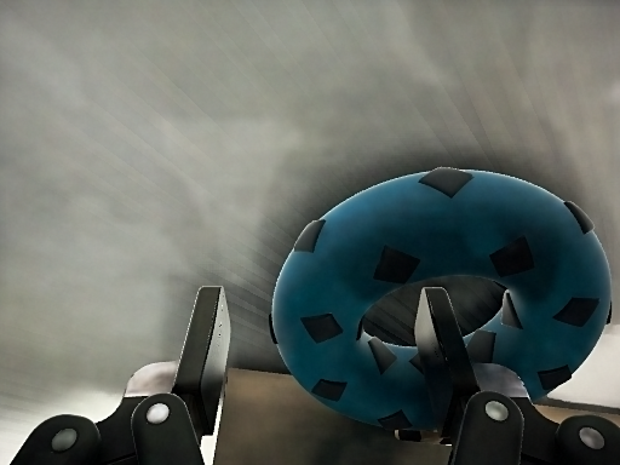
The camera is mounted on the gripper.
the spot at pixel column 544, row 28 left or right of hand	right
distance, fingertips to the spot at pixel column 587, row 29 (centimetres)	10
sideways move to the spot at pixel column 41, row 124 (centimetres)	7 to the left
